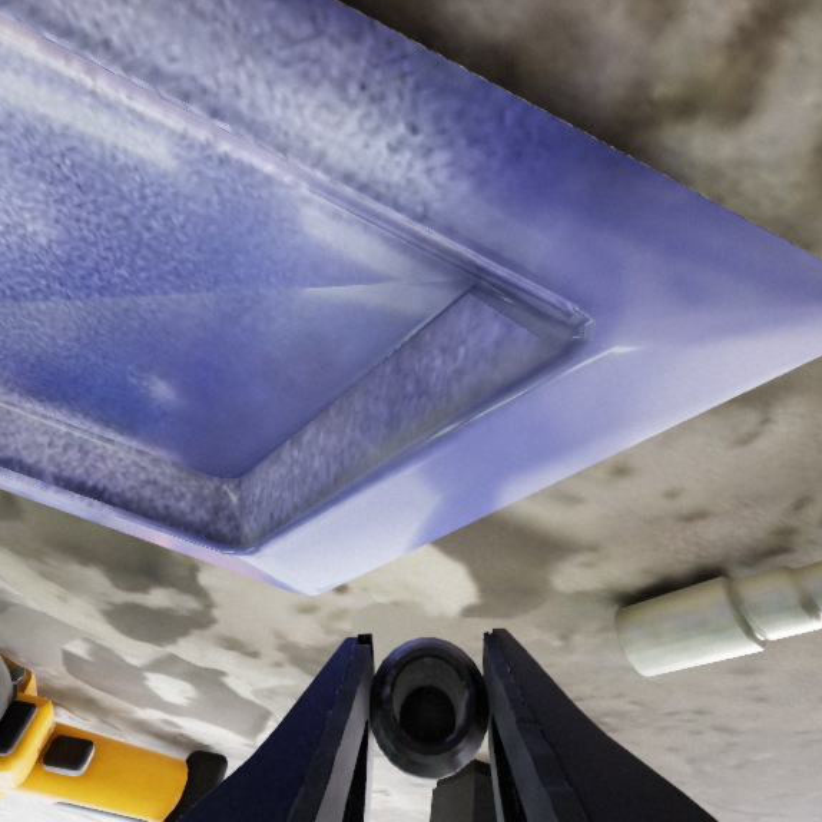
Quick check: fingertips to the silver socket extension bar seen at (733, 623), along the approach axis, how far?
34 millimeters
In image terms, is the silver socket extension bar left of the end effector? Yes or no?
no
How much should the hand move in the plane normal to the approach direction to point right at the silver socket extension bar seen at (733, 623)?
87 millimeters right and 21 millimeters down
